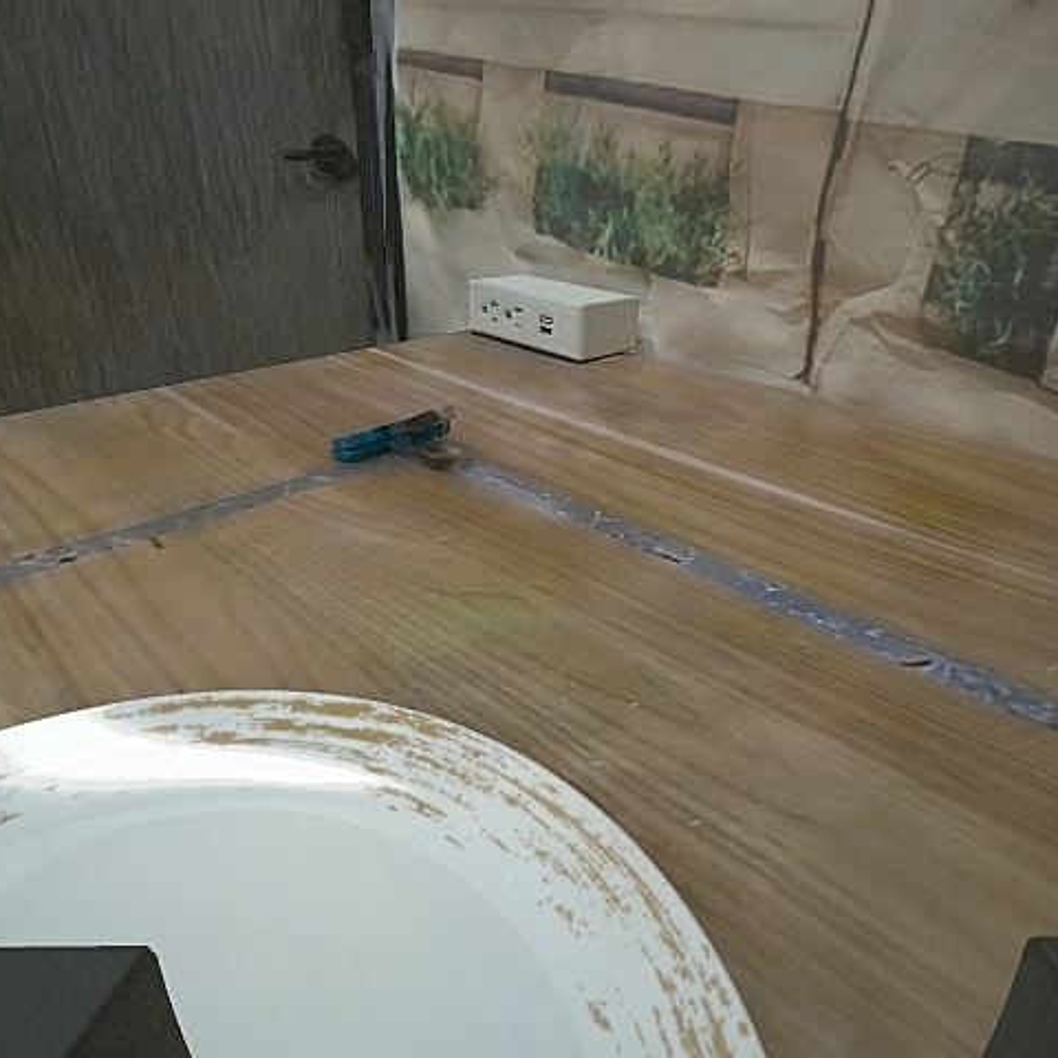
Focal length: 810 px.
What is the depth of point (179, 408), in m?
0.53
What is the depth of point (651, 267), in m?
0.65
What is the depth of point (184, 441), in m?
0.48
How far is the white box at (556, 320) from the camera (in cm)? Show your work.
Physical size ≈ 15.3 cm
Edges: (469, 303), (636, 336)
Size in the image = sqrt((636 - 469)^2 + (336 - 303)^2) = 170 px
Distance from the camera = focal length * physical size / size in the image = 810 * 15.3 / 170 = 72.9 cm
